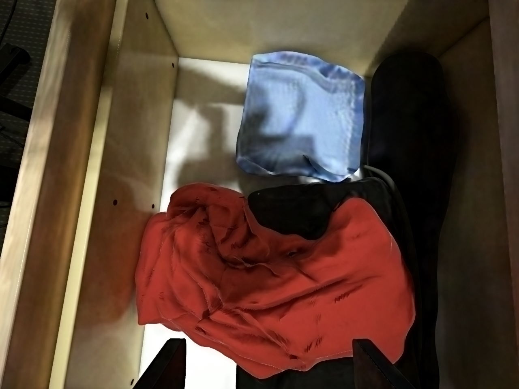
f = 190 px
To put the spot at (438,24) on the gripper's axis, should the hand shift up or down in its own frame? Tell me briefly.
Shift up.
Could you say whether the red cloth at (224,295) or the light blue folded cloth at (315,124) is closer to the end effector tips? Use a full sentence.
Comparing the red cloth at (224,295) with the light blue folded cloth at (315,124), the fingertips are nearer to the red cloth.
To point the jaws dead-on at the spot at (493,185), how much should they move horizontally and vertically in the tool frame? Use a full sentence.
Pointing the fingers straight at the spot at (493,185) calls for a shift of 28.6 centimetres right and 9.9 centimetres up.
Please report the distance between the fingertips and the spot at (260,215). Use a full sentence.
From the end effector fingertips to the spot at (260,215) it is 18.2 centimetres.
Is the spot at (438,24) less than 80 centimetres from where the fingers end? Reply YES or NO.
YES
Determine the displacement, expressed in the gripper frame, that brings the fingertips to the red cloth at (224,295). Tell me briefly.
Move 4.1 centimetres left, 2.3 centimetres down and 11.9 centimetres forward.
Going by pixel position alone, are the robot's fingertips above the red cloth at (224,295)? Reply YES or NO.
NO.
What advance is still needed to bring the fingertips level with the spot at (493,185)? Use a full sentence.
The along-axis distance from the fingertips to the spot at (493,185) works out to 13.8 centimetres.
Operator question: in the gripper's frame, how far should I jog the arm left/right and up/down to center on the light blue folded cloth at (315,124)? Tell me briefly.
Shift 8.6 centimetres right and 20.8 centimetres up.
